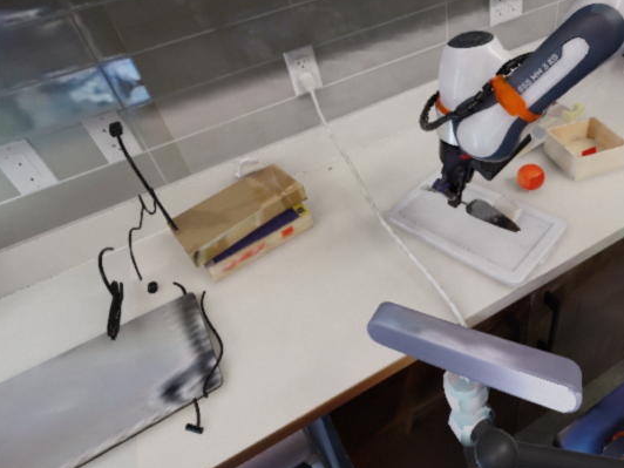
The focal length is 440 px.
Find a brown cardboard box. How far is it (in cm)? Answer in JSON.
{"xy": [215, 214], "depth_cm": 95.7}
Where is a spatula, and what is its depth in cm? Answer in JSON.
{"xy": [481, 205], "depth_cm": 84.9}
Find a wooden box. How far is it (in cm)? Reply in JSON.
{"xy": [567, 138], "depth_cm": 108.7}
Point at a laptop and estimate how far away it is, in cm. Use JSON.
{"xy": [41, 432], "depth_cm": 70.6}
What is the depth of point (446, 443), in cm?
106.1
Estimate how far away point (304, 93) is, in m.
1.082
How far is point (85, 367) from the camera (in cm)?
78.9
